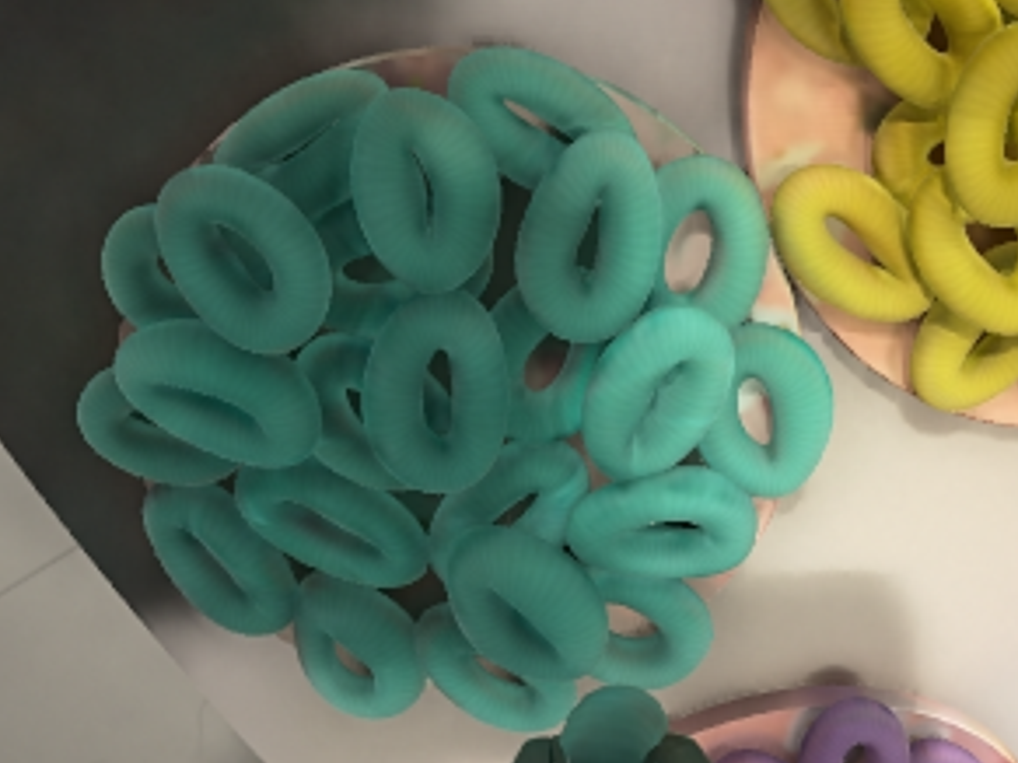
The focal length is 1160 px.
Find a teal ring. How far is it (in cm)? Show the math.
Pixel: (442, 257)
Endpoints: (425, 91), (425, 293)
Size in the image = 293 - 91 = 202 px
True size ≈ 2.5 cm
Distance = focal length · true size / size in the image = 1160 · 2.5 / 202 = 14.4 cm
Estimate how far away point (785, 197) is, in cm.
14.9
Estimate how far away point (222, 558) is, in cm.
16.1
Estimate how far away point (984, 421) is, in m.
0.169
